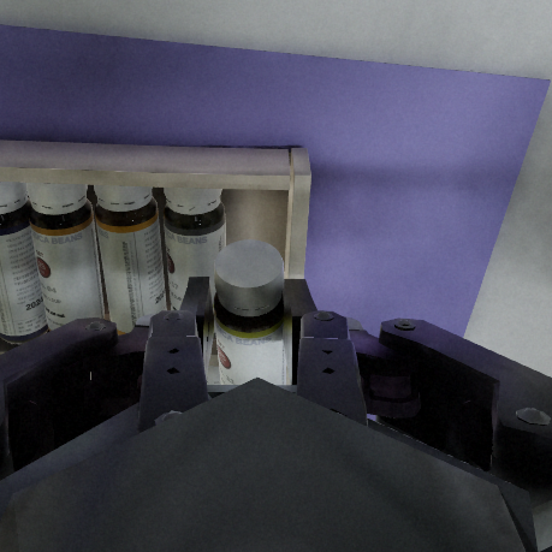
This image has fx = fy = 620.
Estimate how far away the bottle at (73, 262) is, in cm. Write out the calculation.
Actual span ~ 2.4 cm
Opposite edges: (37, 269), (98, 259)
Span in the image = sqrt((98 - 37)**2 + (269 - 259)**2) = 62 px
Distance = focal length * actual span / span in the image = 620 * 2.4 / 62 = 24.0 cm
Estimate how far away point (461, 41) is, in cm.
22.3
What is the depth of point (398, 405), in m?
0.146
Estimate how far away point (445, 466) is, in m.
0.070
